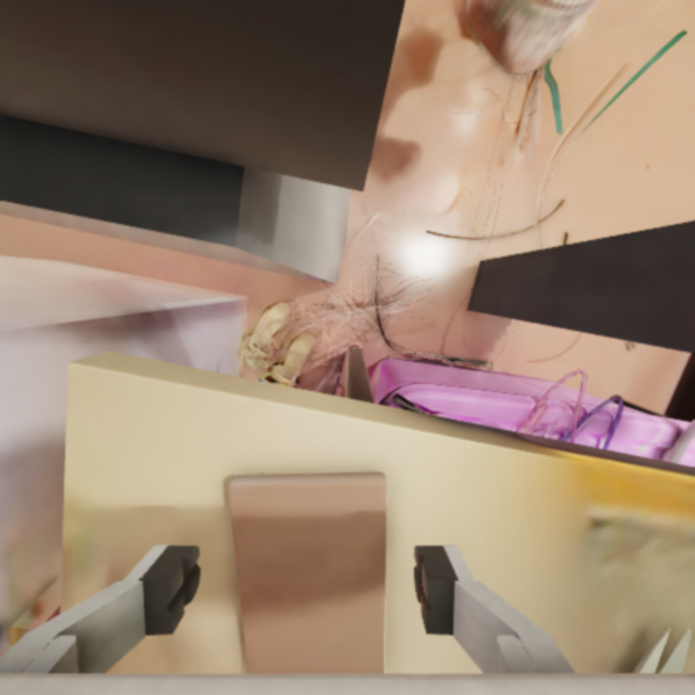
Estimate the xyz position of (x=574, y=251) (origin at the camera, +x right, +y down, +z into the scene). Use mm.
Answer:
(374, -158, 488)

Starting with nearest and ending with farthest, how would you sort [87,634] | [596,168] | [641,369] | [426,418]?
[87,634]
[426,418]
[596,168]
[641,369]

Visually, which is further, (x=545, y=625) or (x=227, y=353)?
(x=227, y=353)

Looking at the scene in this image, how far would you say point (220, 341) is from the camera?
2.182 feet

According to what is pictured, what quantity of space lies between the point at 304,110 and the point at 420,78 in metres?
0.99

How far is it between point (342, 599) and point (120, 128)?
0.18m

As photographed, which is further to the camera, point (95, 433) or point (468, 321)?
point (468, 321)

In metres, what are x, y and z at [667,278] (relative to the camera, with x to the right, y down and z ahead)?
(0.368, -0.079, 0.341)

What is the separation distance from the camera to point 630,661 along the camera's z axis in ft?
0.55

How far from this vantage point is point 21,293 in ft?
1.12

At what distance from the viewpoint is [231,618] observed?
156 millimetres

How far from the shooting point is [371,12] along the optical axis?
0.01 m

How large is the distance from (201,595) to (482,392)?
0.42m

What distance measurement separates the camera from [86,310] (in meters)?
0.33

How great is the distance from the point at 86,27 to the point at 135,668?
0.26 metres

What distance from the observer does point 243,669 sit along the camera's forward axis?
16.3cm

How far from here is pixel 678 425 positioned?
0.47m

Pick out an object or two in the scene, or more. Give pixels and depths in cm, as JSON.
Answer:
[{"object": "flat brown block", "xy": [319, 545], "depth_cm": 13.7}]
